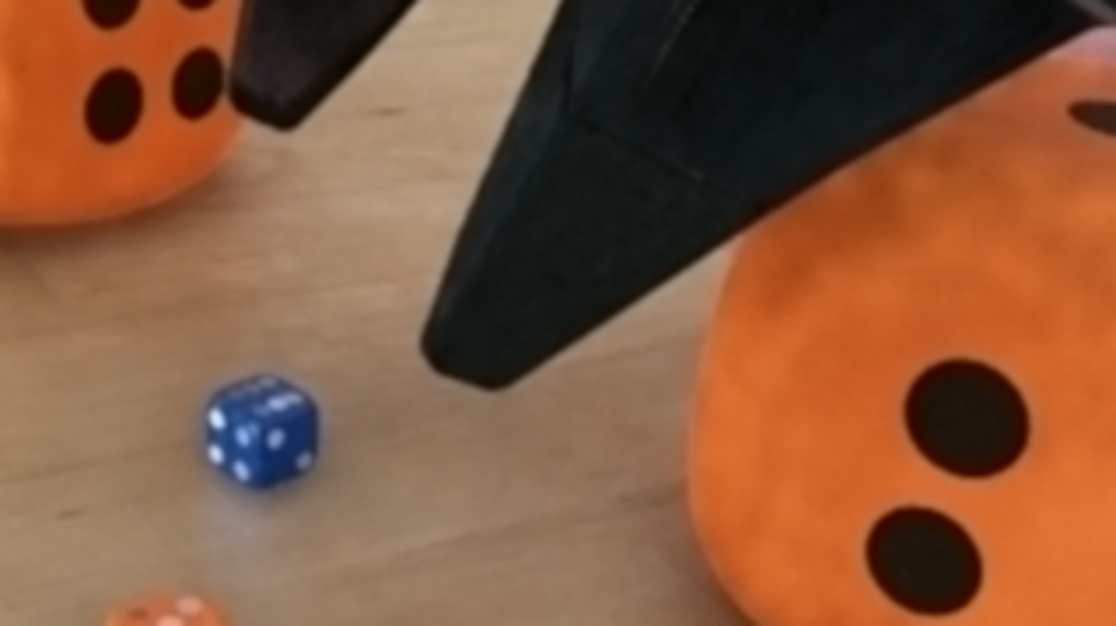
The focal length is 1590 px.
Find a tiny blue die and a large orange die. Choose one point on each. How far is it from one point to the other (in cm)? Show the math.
Tiny blue die: pixel (260, 428), depth ≈ 25.2 cm
Large orange die: pixel (1051, 410), depth ≈ 19.5 cm
Gap across the image ≈ 10.5 cm
Depth gap = 25.2 - 19.5 = 5.7 cm
Total distance = √(gap across the image² + depth gap²) = √(10.5² + 5.7²) = 11.9 cm
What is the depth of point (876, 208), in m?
0.200
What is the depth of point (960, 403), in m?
0.201
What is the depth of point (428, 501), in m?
0.264
